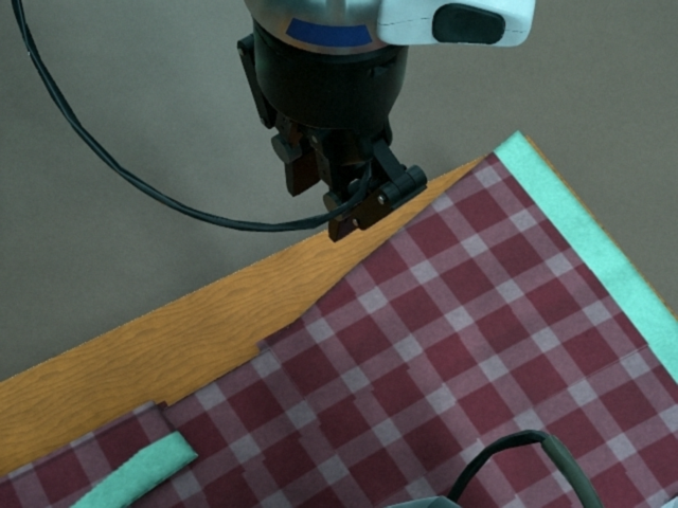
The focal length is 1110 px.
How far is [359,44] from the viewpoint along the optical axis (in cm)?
47.5

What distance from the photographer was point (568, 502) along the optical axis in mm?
650

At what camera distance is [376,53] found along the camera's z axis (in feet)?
1.621

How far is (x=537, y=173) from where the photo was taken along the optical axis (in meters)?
0.774

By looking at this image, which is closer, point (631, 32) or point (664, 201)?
point (664, 201)

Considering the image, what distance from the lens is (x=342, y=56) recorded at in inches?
19.39

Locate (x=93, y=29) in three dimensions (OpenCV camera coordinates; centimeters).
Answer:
(-21.2, -19.4, 95.7)

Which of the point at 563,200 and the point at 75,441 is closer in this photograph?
the point at 75,441

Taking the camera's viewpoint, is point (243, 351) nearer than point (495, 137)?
Yes

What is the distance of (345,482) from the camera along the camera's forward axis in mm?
651

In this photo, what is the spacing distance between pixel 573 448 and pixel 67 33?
1.844 ft

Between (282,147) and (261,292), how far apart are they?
0.413 feet

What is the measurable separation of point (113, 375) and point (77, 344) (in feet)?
0.413

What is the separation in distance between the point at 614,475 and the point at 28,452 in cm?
34.8

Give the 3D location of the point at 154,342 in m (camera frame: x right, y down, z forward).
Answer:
(-0.116, 0.056, 0.698)

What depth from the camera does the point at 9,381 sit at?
2.229 feet

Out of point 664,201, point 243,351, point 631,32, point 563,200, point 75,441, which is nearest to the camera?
point 75,441

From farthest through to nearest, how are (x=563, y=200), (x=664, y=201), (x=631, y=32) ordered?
(x=631, y=32), (x=664, y=201), (x=563, y=200)

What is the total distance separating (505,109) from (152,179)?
0.299 meters

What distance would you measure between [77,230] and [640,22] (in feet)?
1.719

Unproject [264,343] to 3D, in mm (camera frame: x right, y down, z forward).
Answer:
(-47, 56, 696)

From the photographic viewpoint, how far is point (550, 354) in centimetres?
70.0

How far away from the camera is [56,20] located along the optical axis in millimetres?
960
